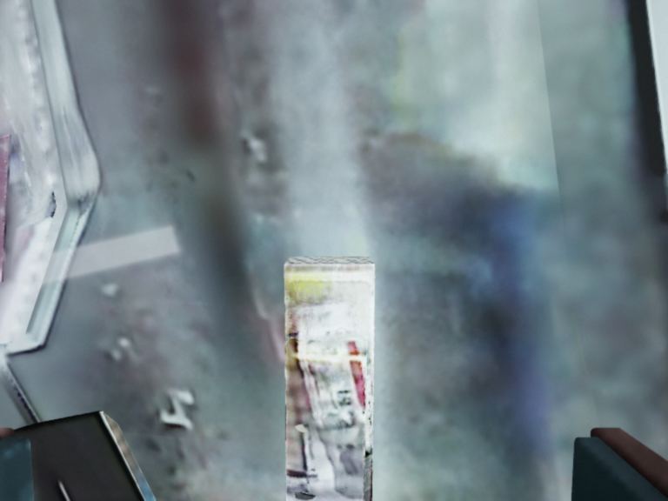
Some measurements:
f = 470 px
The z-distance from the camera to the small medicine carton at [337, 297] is 197 mm.
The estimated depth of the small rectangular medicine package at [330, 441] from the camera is 201 mm.
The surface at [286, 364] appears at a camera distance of 199 mm.
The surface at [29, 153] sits 206 mm from the camera.
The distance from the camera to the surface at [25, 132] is 205 mm.
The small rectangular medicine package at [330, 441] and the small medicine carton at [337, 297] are 63 mm apart.
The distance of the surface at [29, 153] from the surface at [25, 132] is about 9 mm.
